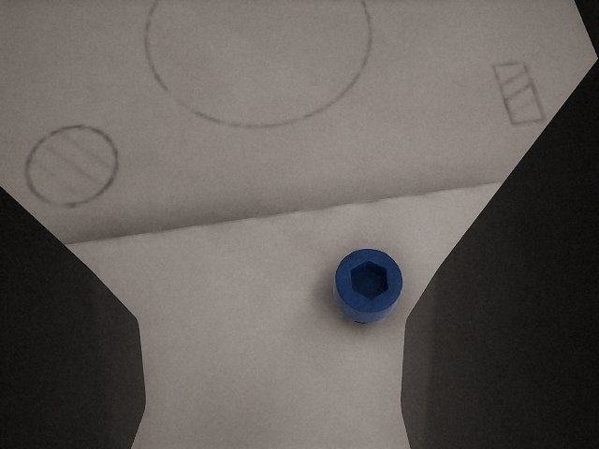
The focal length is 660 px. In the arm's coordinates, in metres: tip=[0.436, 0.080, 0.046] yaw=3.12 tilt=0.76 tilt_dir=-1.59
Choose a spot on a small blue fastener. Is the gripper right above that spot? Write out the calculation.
Small blue fastener: at (365, 298)
Where the gripper would land: (283, 419)
Error right in the picture ≈ 0.016 m
Error up in the picture ≈ 0.019 m
Picture right, in the arm's axes = (cos(yaw), sin(yaw)) = (cos(3.12), sin(3.12)) = (-1.000, 0.022)
Picture up, in the arm's axes = (-sin(yaw), cos(yaw)) = (-0.022, -1.000)
Move = error right · picture right + error up · picture up = 0.016 · (-1.000, 0.022) + 0.019 · (-0.022, -1.000) = (-0.016, -0.019) m
Goal = tip + move = (0.436, 0.080) + (-0.016, -0.019) = (0.420, 0.061) m
Length of the move = √((-0.016)² + (-0.019)²) = 0.025 m
Lined up (within 0.02 m)? 0.025 ≥ 0.02, so no
